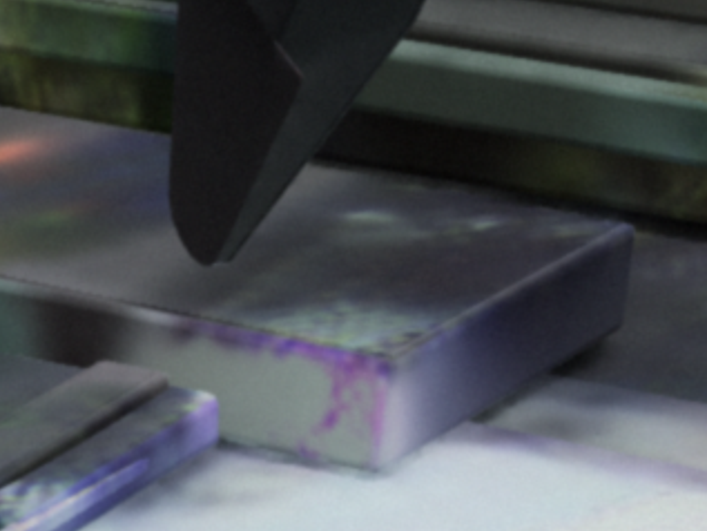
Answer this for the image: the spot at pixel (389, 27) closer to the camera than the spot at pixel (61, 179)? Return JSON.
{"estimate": true}
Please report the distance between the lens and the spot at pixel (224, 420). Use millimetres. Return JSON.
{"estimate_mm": 675}
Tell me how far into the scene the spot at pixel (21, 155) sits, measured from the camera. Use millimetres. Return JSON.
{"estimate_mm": 760}
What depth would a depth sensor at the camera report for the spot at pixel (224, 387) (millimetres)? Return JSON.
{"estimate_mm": 673}
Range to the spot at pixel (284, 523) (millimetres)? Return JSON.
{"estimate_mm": 646}
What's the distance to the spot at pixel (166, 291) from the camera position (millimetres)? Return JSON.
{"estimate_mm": 685}
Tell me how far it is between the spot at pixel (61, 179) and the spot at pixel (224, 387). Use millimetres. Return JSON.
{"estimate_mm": 89}
